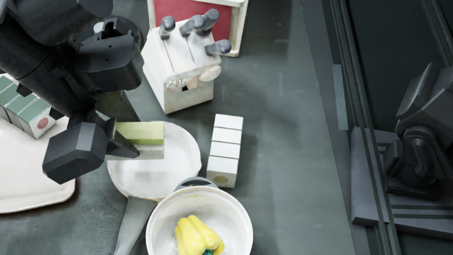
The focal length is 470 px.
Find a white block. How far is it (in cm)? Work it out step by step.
Position in the image: (221, 122)
Edges: (214, 120), (242, 124)
Span in the image = sqrt((242 - 214)^2 + (124 - 120)^2) = 28 px
Physical span: about 3.7 cm
Distance from the camera = focal length * physical span / span in the image = 470 * 3.7 / 28 = 62.1 cm
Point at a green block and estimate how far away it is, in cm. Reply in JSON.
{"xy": [15, 107], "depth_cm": 60.7}
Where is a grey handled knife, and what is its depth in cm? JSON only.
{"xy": [199, 23], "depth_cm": 53.3}
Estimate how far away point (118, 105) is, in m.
0.536
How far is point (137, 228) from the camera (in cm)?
52.5
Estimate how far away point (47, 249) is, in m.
0.542
